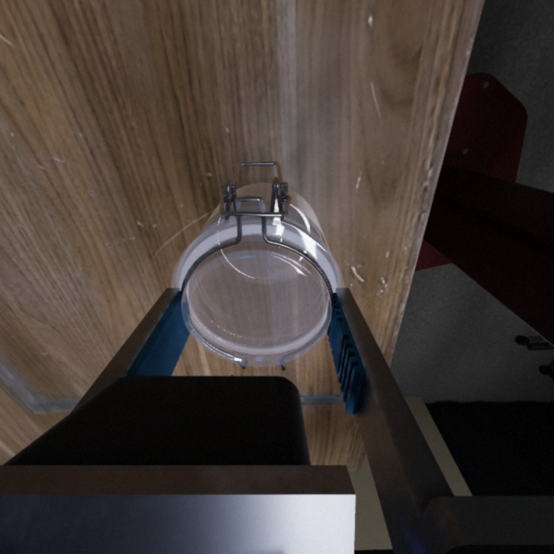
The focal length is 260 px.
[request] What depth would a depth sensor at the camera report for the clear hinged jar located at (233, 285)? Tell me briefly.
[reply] Roughly 4.2 in.
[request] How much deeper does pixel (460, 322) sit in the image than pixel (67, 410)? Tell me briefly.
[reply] 41.9 in, approximately.
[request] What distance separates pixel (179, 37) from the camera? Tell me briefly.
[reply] Estimated at 6.2 in.
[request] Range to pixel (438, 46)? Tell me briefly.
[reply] It's roughly 6.2 in from the lens.
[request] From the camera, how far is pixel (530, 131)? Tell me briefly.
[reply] Depth: 37.1 in.
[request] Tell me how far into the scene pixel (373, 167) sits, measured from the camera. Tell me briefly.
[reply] I'd estimate 7.7 in.
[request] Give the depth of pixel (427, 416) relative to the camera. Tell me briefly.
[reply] 64.6 in from the camera.
